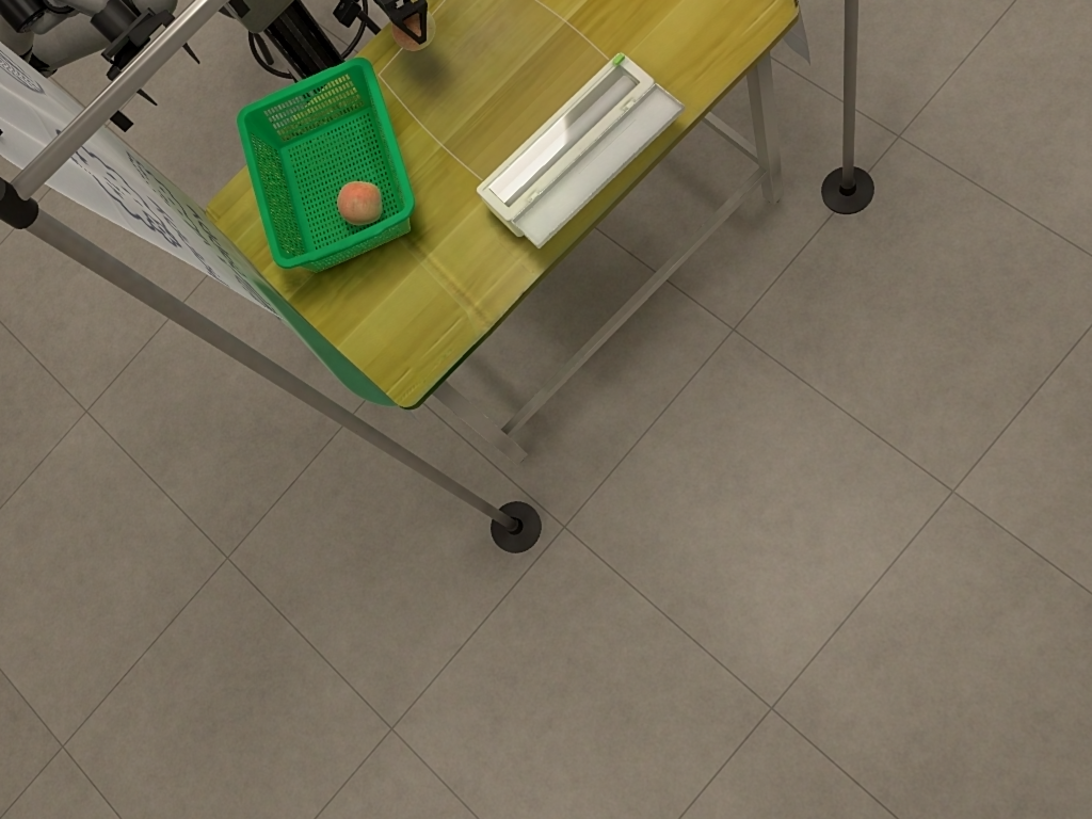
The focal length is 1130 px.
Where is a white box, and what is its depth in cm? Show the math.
Pixel: (598, 146)
Edges: (503, 223), (653, 80)
Size in pixels = sqrt((653 - 503)**2 + (223 - 80)**2) = 207 px
True size ~ 35.2 cm
Depth = focal length * true size / size in pixels = 1130 * 35.2 / 207 = 192.2 cm
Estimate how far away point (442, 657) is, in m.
2.584
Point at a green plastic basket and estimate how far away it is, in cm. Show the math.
Pixel: (366, 75)
Edges: (297, 82), (353, 256)
Size in pixels = sqrt((353 - 297)**2 + (256 - 82)**2) = 183 px
True size ~ 34.1 cm
Depth = focal length * true size / size in pixels = 1130 * 34.1 / 183 = 210.6 cm
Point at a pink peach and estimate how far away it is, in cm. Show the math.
Pixel: (359, 205)
Edges: (336, 203), (381, 203)
Size in pixels = 381 - 336 = 45 px
True size ~ 7.8 cm
Depth = focal length * true size / size in pixels = 1130 * 7.8 / 45 = 195.9 cm
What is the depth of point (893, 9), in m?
2.743
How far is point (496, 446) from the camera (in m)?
2.483
